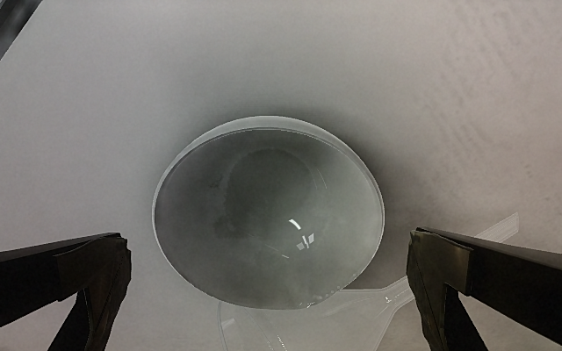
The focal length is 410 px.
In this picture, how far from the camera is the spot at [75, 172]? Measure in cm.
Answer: 14 cm
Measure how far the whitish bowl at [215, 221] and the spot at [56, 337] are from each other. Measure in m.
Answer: 0.06 m
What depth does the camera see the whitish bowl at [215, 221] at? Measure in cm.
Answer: 14 cm
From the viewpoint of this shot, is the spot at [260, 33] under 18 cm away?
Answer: yes
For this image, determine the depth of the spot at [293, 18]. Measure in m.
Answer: 0.11 m
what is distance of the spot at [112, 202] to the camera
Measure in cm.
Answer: 14 cm
